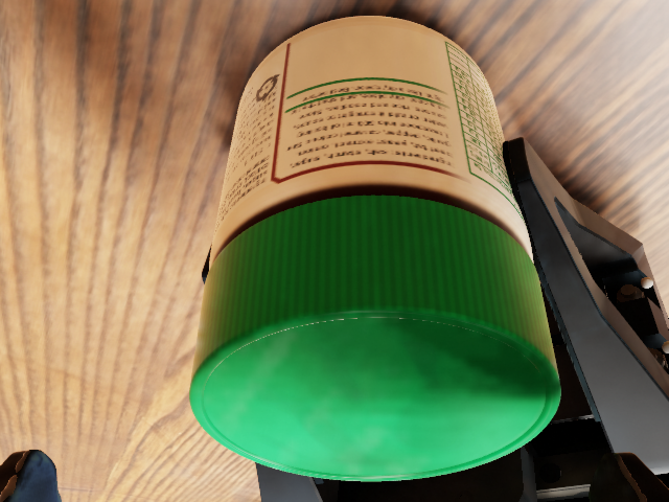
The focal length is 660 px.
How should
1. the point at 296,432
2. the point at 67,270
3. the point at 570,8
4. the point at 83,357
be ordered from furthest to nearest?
the point at 83,357, the point at 67,270, the point at 570,8, the point at 296,432

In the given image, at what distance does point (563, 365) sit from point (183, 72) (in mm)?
130

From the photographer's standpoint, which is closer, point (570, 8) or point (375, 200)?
point (375, 200)

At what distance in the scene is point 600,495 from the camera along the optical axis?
106mm

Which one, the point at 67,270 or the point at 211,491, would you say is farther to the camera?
the point at 211,491

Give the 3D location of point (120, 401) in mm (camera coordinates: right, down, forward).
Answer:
(-98, 69, 304)

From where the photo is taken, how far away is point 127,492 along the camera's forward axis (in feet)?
1.289

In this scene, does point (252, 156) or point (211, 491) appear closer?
point (252, 156)

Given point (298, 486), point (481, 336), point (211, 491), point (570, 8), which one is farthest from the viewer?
point (211, 491)

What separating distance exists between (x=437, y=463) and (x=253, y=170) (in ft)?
0.237

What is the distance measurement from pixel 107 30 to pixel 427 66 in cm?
7.8

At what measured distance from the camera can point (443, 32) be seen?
6.16 inches

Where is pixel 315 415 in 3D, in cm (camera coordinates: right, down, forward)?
(-0.4, 3.1, 12.3)

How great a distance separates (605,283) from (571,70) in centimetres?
5.8

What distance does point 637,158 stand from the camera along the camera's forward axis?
0.185 metres

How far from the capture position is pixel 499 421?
0.408 ft

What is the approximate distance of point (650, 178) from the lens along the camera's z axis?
190mm

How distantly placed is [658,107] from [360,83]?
0.089m

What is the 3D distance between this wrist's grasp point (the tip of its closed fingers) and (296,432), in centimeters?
2.1

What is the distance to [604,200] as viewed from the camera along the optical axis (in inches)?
7.77

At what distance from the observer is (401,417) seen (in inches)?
4.87

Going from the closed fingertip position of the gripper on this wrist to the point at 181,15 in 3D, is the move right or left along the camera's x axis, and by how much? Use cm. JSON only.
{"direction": "left", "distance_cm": 3.5}

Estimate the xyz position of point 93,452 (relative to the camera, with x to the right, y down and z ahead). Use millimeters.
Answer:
(-127, 106, 350)

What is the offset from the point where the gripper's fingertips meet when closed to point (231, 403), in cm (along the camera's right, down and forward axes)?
(-1.8, -0.9, 1.0)

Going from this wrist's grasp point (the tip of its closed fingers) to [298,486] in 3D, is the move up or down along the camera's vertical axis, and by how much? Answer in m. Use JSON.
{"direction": "down", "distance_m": 0.025}

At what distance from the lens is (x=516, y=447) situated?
0.432 ft

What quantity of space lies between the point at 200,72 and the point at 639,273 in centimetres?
12.5
